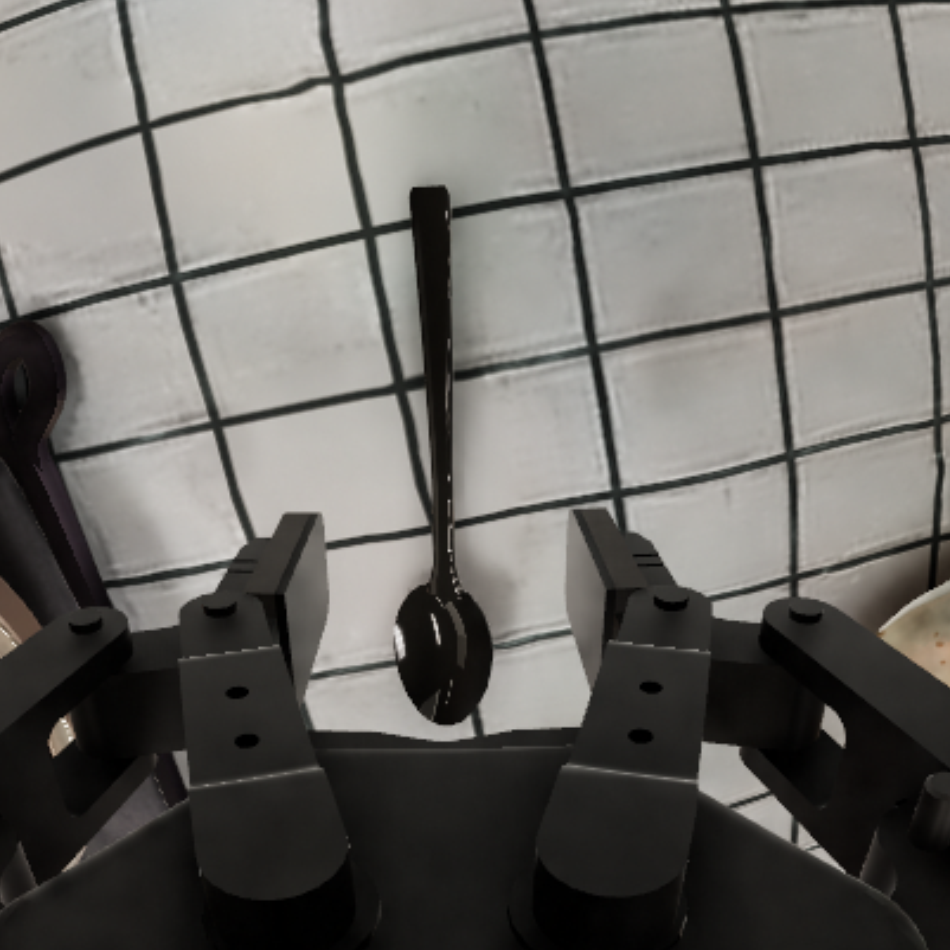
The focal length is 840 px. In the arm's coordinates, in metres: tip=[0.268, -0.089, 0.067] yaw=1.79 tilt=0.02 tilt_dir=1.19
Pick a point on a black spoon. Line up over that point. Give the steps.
Black spoon: pixel (448, 617)
Where the gripper would land: (443, 476)
Gap right in the image ≈ 0.000 m
Gap up in the image ≈ -0.041 m
Image right, in the arm's axes = (cos(yaw), sin(yaw)) = (cos(1.79), sin(1.79)) = (-0.217, 0.976)
Image up, in the arm's axes = (-sin(yaw), cos(yaw)) = (-0.976, -0.217)
Move = gap right * image right + gap up * image up = 0.000 * (-0.217, 0.976) + (-0.041) * (-0.976, -0.217) = (0.040, 0.009) m
Target = tip + move = (0.268, -0.089) + (0.040, 0.009) = (0.308, -0.080) m
Distance to move = sqrt(0.040^2 + 0.009^2) = 0.041 m
Lined up before the move (within 0.02 m)? 0.041 >= 0.02, so no
